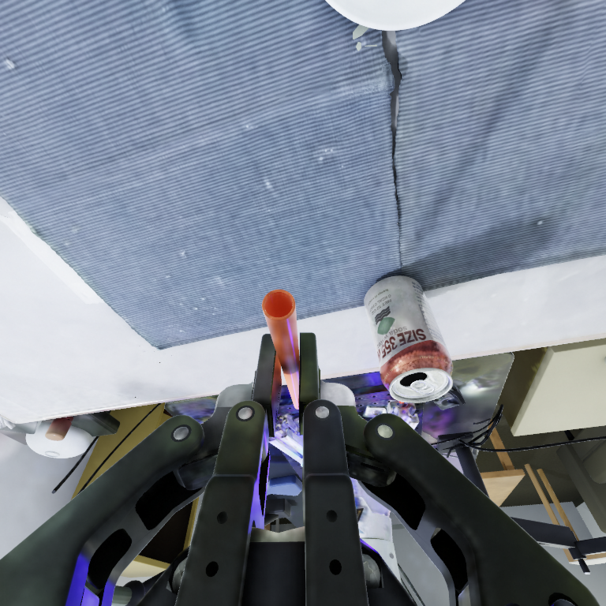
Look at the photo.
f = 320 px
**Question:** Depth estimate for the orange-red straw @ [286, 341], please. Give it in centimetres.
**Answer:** About 9.4 cm from the camera.

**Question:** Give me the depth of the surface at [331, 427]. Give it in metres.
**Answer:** 0.094 m or so.

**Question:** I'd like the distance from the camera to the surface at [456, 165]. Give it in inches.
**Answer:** 10.6 in or so.

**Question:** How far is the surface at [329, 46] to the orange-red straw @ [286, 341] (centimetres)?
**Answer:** It comes to 21.7 cm.

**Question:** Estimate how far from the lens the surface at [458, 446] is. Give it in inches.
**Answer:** 26.7 in, roughly.

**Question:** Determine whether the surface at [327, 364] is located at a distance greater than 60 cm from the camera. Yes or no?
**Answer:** no

